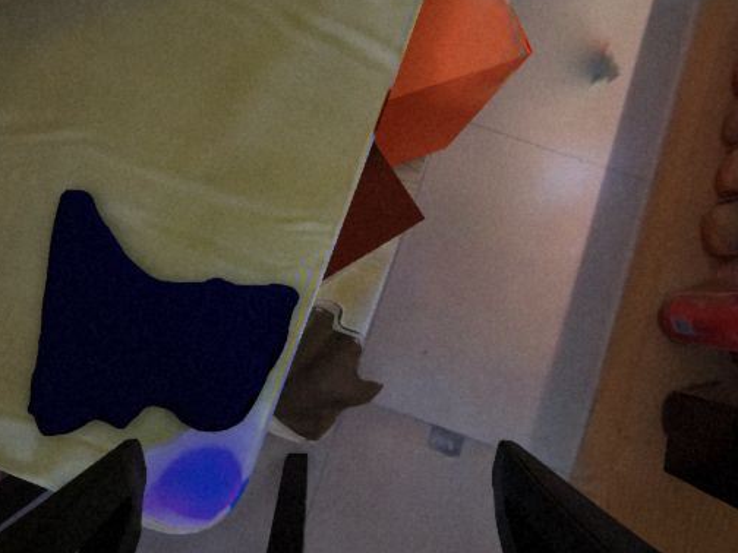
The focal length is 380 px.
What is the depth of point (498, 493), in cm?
9.1
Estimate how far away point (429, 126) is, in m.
0.512
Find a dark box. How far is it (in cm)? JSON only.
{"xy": [712, 451], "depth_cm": 57.6}
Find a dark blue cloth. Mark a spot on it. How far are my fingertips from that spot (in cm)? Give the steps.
Where the fingertips would meet: at (316, 464), depth ≈ 9.5 cm
Dark blue cloth: at (97, 294), depth ≈ 26.9 cm
Forward = object depth − fingertip depth = 26.9 − 9.5 = 17.4 cm
Right of the fingertips ≈ -15.7 cm
Down from the fingertips ≈ -2.2 cm
Straight-line distance = √(forward² + right² + down²) = √(17.4² + (-15.7)² + (-2.2)²) = 23.5 cm
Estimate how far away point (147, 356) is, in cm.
26.4
